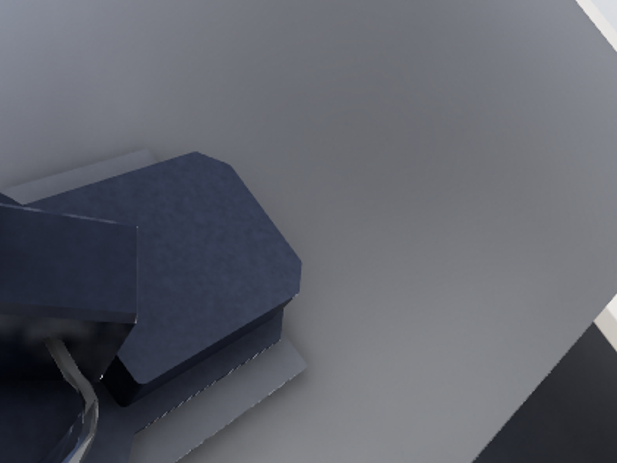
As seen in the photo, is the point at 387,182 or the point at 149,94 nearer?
the point at 149,94

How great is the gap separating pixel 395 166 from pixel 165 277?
0.217 meters

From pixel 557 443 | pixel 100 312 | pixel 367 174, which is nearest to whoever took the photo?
pixel 100 312

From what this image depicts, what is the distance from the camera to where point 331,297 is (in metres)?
0.346

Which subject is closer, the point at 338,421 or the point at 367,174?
the point at 338,421

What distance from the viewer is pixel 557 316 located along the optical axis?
43.0 cm

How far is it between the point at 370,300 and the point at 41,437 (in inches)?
8.34

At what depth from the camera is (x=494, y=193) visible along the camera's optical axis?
47.3 centimetres

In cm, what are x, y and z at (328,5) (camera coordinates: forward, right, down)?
(49.8, 1.7, -17.2)

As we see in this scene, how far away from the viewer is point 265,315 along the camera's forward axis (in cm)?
28.0

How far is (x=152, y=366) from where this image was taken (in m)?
0.240

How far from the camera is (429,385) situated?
0.344m

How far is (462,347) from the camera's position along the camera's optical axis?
1.216ft

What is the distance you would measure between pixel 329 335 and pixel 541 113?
1.186 ft

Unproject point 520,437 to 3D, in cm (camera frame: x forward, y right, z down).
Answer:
(151.5, 54.5, 52.8)

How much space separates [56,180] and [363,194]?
179 millimetres

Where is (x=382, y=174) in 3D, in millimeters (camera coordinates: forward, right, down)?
(422, 51, -38)

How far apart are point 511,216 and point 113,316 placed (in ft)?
1.226

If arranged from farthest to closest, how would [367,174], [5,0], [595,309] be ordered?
1. [595,309]
2. [367,174]
3. [5,0]

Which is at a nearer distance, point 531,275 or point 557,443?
point 531,275

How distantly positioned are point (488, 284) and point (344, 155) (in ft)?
0.427

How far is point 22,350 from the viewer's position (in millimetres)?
164

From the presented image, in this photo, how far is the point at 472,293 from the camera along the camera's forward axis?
401 mm
